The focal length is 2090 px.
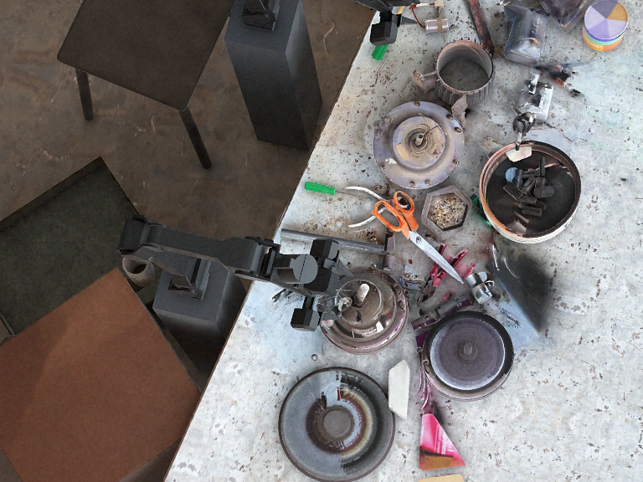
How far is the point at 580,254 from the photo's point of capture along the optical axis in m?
4.453

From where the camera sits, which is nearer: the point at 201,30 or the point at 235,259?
the point at 235,259

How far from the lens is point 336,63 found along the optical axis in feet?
17.905

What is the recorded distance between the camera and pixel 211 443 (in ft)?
14.469

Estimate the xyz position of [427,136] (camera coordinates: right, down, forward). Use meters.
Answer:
(0.226, -0.222, 4.451)

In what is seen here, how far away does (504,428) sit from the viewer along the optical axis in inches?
172.48

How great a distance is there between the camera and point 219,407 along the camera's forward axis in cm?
442.6

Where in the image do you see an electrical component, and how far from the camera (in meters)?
(434, 24), 4.554 meters

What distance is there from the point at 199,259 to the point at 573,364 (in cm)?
81.9

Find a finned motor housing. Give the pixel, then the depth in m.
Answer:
(429, 78), 4.473 m

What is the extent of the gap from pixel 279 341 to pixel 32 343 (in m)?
0.541

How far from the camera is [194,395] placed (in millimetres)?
4468

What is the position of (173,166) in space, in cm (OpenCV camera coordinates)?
(-38.4, -19.3, 542.2)

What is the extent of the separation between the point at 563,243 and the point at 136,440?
1.005 m

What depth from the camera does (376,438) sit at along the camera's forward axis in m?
4.361

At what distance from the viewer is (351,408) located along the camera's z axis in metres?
4.376

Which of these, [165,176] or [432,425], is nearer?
[432,425]

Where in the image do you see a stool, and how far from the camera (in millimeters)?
(144, 38), 4974 millimeters

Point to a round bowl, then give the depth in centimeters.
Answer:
(545, 192), 439.9 centimeters

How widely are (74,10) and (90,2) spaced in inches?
21.28
